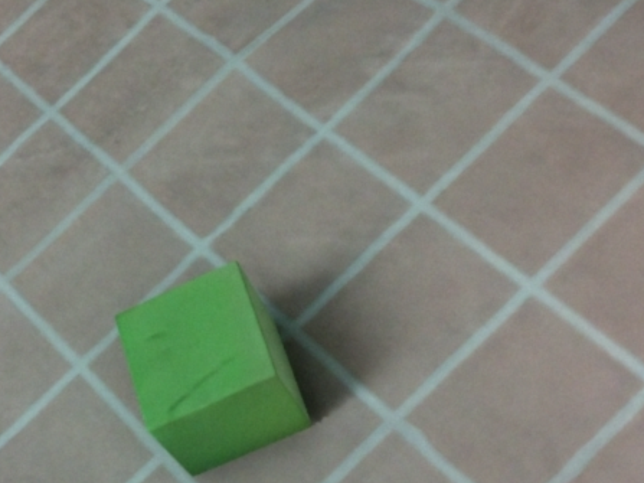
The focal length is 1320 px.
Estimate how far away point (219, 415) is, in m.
0.315
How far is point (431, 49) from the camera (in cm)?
36.8
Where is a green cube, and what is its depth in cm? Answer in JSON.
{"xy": [180, 343], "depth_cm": 31.9}
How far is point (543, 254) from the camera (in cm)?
33.0
